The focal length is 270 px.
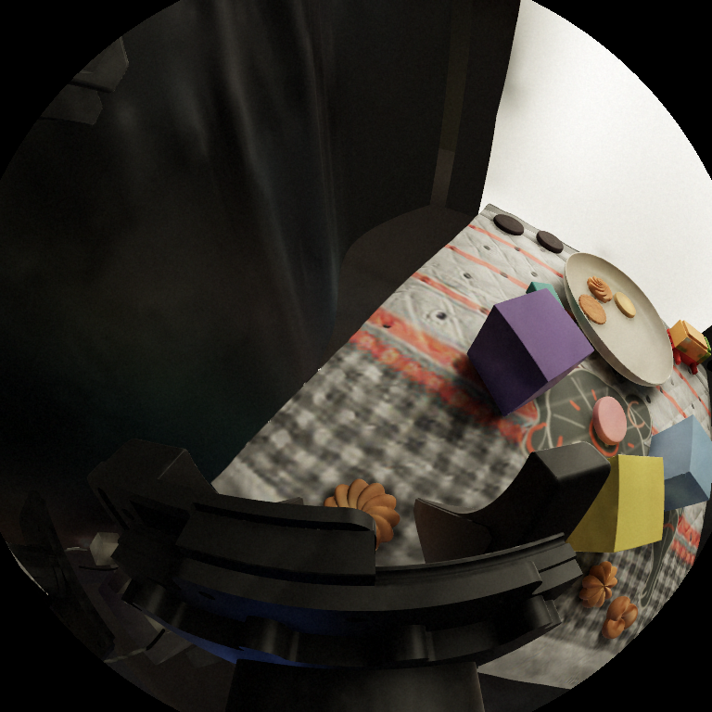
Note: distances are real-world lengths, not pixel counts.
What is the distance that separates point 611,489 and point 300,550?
7.19 inches

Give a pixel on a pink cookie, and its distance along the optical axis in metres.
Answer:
(614, 419), 0.160 metres

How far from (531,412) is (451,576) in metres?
0.195

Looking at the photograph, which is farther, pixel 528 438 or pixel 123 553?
pixel 528 438

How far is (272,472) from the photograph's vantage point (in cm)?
16.5

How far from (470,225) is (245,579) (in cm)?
38.3

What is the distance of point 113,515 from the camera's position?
0.121 feet

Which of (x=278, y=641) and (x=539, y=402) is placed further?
(x=539, y=402)

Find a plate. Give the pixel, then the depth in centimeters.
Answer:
[635, 337], 21.0 centimeters

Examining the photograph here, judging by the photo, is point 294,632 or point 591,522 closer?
point 294,632

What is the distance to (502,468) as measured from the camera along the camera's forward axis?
16.1cm

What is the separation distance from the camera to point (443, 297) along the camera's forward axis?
0.785 feet

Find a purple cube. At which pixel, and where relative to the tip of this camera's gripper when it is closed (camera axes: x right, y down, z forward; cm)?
[523,362], offset (10.0, -8.2, 0.2)

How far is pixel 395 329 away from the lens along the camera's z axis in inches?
8.67

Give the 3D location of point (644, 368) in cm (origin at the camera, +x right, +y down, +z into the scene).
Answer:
(33.4, 1.4, 18.9)

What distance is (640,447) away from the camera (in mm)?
151

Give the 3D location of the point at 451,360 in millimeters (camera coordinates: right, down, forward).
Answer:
(75, 3, 204)

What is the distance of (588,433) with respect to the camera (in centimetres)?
16.7

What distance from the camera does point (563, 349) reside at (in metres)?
0.138

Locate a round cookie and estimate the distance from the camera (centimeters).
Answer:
(586, 303), 23.1 centimeters

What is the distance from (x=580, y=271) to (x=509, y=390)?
254 mm
